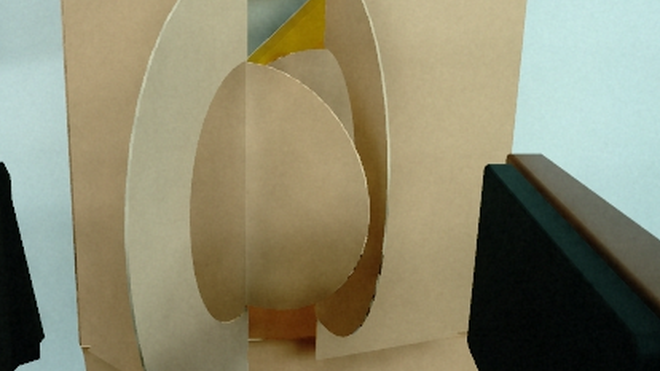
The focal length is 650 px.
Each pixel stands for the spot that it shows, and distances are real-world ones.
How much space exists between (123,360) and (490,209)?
8.7 centimetres

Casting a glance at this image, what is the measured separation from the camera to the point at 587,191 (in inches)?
2.68

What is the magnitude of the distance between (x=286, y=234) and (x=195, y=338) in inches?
0.86

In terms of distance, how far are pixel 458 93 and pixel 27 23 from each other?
0.133 meters

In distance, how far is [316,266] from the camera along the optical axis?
9.9cm

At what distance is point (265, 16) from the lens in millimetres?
205

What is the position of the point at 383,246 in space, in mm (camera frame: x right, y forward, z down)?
(8, 97, 9)

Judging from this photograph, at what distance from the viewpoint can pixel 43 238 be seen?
0.210m

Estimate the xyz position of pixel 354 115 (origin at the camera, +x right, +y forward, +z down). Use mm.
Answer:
(4, 107, -12)

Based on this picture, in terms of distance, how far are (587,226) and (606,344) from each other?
0.53 inches

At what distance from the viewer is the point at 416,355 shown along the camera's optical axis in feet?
0.504

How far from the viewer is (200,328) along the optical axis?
0.088m

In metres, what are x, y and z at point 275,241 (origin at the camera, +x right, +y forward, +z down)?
(-0.009, 0.102, 0.009)

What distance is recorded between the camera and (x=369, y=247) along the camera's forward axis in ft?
0.338

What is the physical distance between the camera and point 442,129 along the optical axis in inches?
5.45

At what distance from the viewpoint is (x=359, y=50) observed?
0.339 ft

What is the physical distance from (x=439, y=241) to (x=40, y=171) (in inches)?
5.17
